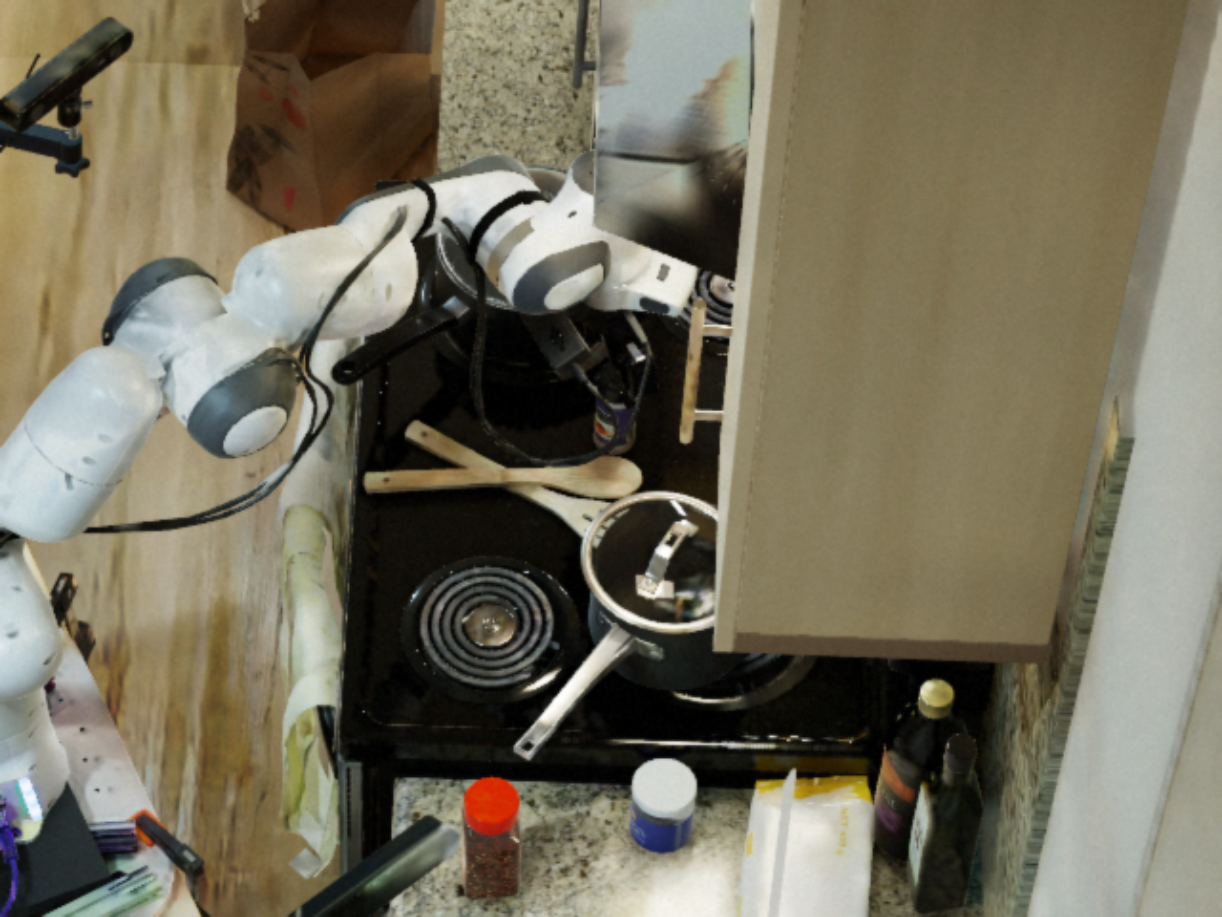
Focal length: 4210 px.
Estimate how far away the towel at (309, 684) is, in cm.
481.0
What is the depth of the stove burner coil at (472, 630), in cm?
446.7
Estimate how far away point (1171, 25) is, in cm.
311.5
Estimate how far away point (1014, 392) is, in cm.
347.1
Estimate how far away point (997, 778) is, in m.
4.228
